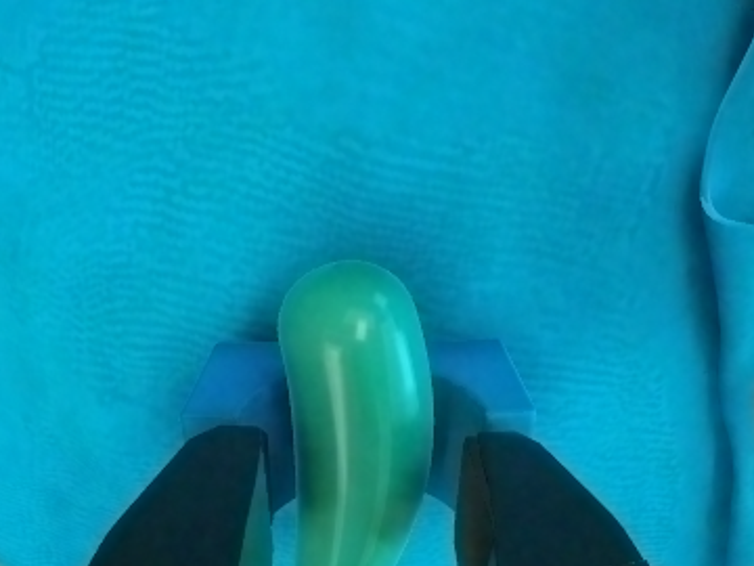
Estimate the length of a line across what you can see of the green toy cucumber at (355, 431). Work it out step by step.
Real size ≈ 2.3 cm
Endpoints: (293, 436), (433, 426)
Size in pixels = √((433 − 293)² + (436 − 426)²) = 140 px
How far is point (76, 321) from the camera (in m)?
0.117
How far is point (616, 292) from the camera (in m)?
0.115
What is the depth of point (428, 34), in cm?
10.2
